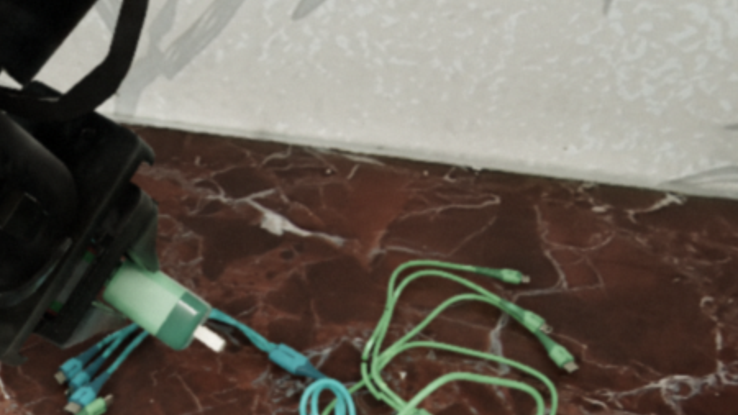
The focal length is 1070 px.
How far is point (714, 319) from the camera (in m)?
0.783
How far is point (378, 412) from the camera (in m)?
0.682
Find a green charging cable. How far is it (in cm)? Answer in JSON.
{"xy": [561, 356], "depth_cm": 72.5}
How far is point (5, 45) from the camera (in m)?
0.330
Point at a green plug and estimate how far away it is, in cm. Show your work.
Position in the image: (135, 284)
Opposite edges: (151, 334), (183, 286)
Size in the image = sqrt((183 - 151)**2 + (334 - 286)**2) = 58 px
Real size ~ 2.7 cm
Distance = focal length * real size / size in the image = 1070 * 2.7 / 58 = 49.8 cm
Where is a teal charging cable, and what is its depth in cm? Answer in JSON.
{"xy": [299, 364], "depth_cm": 68.6}
